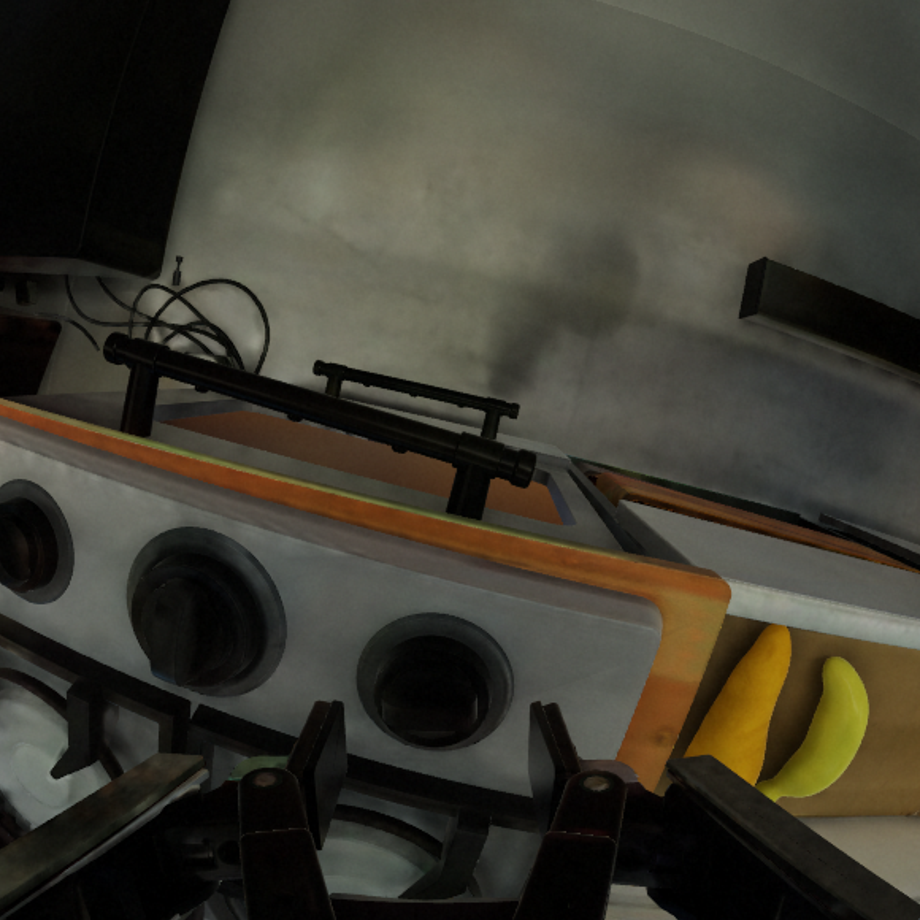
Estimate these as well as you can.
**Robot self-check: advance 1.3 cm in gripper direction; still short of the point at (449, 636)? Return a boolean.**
True

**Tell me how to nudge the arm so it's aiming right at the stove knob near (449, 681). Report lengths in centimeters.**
Right: 0.3 cm, up: 0.4 cm

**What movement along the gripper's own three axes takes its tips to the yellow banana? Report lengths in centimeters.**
Right: 19.9 cm, down: 6.0 cm, forward: 9.5 cm

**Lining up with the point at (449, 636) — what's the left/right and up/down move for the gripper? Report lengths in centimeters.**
Right: 0.3 cm, up: 1.4 cm

